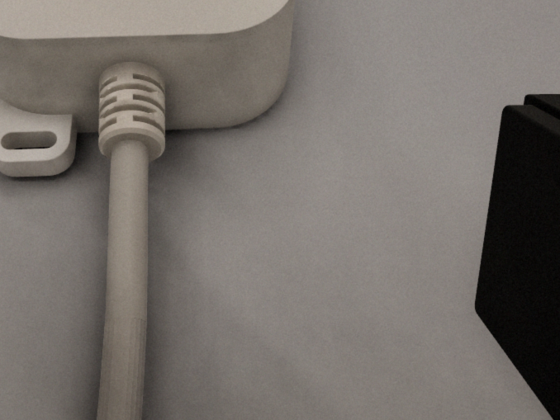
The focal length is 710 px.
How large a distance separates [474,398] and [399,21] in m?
0.092

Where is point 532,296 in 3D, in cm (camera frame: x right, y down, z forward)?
(2.6, 0.9, 7.7)

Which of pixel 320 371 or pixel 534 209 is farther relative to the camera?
pixel 320 371

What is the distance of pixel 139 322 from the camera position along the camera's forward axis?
11.6 centimetres

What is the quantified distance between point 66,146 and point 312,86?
58 millimetres

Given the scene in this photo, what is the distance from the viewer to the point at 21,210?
14.4 centimetres

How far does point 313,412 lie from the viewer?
0.129 meters

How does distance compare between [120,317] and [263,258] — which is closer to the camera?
[120,317]

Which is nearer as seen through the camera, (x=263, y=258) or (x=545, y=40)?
(x=263, y=258)

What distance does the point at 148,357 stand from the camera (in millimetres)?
131

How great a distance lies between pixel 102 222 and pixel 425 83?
0.080 metres

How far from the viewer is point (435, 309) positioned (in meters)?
0.141

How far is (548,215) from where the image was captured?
7.3cm

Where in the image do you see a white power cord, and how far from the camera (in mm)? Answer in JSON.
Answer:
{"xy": [130, 345], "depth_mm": 114}

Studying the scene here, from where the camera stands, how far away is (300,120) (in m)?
0.160

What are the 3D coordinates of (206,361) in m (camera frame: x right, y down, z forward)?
(-0.014, 0.028, 0.132)

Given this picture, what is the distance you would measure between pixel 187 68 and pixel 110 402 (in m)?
0.065

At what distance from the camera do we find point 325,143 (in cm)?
15.8
